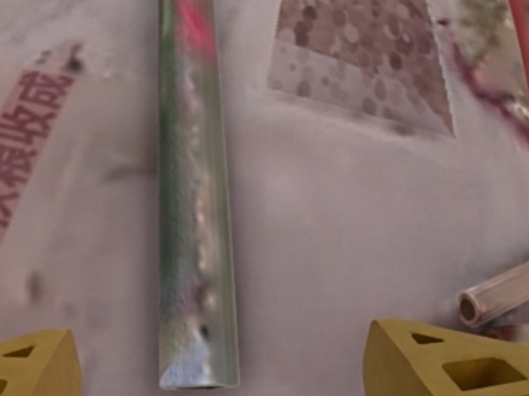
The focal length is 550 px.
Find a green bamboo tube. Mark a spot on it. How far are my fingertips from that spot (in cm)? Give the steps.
Where the fingertips would meet: pixel (223, 344), depth ≈ 9.4 cm
Green bamboo tube: pixel (187, 78), depth ≈ 17.4 cm
Forward = object depth - fingertip depth = 17.4 - 9.4 = 8.0 cm
Right of the fingertips ≈ -0.7 cm
Down from the fingertips ≈ -5.8 cm
Total distance = √(forward² + right² + down²) = √(8.0² + (-0.7)² + (-5.8)²) = 9.9 cm
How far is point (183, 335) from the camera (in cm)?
13.7
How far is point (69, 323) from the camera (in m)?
0.159
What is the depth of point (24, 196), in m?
0.179
